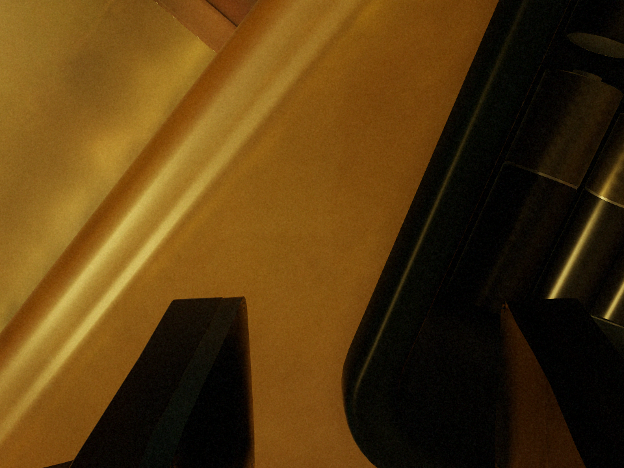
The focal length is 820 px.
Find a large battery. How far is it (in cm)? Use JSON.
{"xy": [583, 121], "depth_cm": 15.1}
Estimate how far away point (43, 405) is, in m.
0.183
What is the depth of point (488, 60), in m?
0.114
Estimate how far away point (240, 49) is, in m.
0.164
